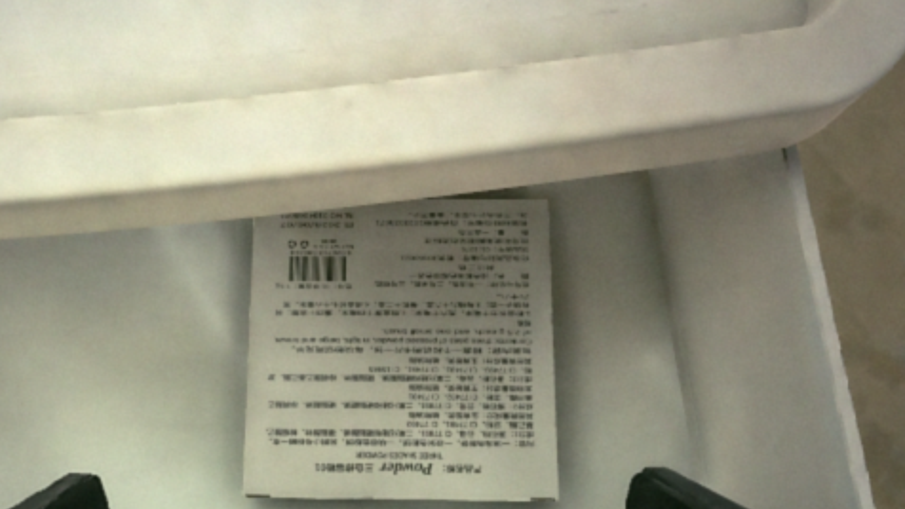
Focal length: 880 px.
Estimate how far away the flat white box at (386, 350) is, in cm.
22.3
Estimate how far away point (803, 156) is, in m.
0.41
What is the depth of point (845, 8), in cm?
15.5
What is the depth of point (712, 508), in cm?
11.9
